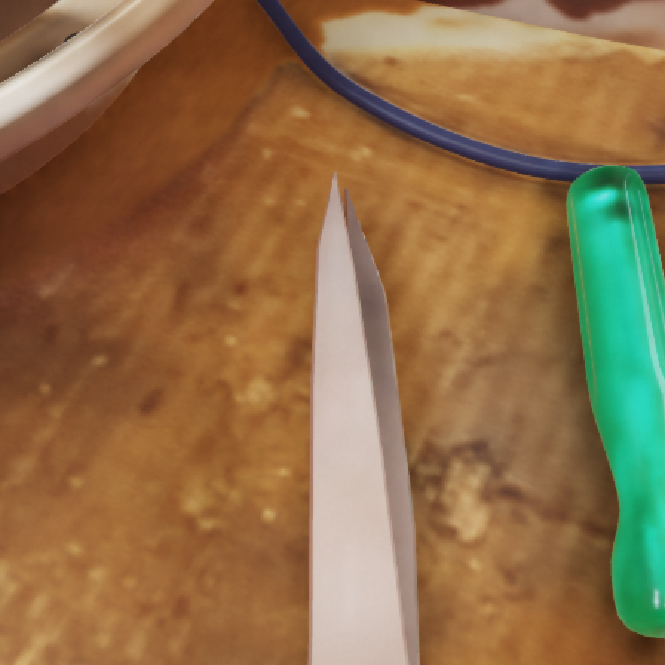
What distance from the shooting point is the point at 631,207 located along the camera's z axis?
0.160 m

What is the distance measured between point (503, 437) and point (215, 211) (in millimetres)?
73

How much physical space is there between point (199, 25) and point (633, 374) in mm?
126

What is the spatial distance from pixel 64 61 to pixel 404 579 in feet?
0.256

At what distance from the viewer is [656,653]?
0.437 ft

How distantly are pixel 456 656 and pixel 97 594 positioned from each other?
0.193 feet

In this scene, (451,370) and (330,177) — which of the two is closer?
(451,370)

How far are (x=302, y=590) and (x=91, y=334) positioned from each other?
6.3 cm

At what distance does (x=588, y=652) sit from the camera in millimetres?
133

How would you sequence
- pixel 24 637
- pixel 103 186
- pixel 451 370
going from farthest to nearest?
pixel 103 186, pixel 451 370, pixel 24 637

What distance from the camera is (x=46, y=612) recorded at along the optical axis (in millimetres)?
136

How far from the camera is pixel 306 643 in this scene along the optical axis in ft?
0.438

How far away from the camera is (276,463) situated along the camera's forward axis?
14.9 cm

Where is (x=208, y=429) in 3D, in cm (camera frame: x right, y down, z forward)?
(-2.2, 1.7, 15.3)

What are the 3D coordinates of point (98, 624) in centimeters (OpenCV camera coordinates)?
(-3.8, 4.7, 13.5)

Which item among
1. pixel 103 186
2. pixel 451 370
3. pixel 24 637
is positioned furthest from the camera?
pixel 103 186

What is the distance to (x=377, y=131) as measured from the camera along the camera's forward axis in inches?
7.42

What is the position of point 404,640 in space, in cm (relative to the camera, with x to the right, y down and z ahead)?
(0.9, 3.9, 10.8)

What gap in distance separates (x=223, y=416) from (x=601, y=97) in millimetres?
108

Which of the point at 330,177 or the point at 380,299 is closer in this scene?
the point at 380,299

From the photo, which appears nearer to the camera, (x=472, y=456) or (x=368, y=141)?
(x=472, y=456)

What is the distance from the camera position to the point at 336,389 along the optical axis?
127mm

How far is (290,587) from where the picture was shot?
5.44 inches
